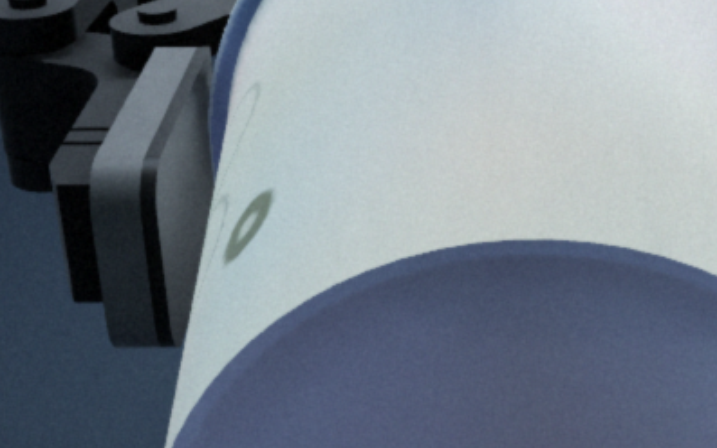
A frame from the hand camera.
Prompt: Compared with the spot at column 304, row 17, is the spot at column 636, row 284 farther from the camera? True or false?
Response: false

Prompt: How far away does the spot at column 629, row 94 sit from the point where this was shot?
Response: The spot at column 629, row 94 sits about 105 mm away.

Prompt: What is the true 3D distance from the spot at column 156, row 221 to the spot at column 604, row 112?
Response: About 57 mm apart.

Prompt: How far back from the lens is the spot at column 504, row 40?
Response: The camera is 112 mm from the spot at column 504, row 40.

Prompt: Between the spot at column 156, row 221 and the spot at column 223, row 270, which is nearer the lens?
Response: The spot at column 223, row 270 is closer.

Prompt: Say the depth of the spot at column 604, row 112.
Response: 101 mm or so.

